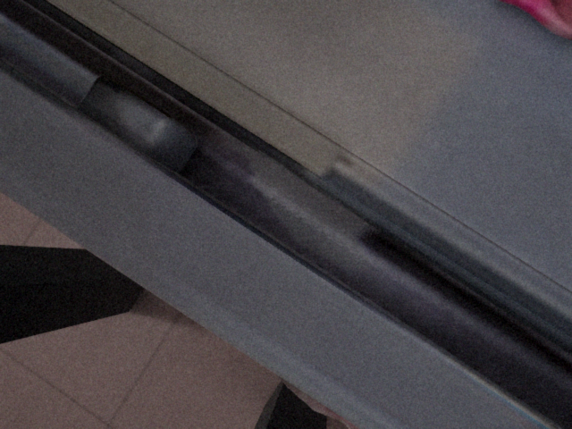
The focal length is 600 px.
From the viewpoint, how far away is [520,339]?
0.657 ft

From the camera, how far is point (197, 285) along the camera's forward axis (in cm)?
16.1

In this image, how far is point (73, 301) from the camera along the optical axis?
4.561 ft

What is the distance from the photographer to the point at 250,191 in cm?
21.1

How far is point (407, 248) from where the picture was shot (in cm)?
20.6

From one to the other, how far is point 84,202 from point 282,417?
48.77 inches

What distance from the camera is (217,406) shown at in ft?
6.111

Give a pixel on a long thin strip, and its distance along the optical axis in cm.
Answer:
(186, 71), 17.2 cm

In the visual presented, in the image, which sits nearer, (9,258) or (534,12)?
(534,12)

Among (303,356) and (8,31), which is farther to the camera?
(8,31)

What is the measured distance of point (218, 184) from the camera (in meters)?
0.212

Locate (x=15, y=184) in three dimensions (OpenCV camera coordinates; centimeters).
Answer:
(-7.6, -0.8, 16.8)

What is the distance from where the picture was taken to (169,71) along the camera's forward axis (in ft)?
0.566

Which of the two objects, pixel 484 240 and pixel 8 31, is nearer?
pixel 484 240

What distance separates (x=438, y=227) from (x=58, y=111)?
0.111 m

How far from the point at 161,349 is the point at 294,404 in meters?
0.581

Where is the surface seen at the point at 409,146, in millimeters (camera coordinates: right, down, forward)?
(34, -19, 166)

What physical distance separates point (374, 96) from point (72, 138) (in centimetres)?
8.5
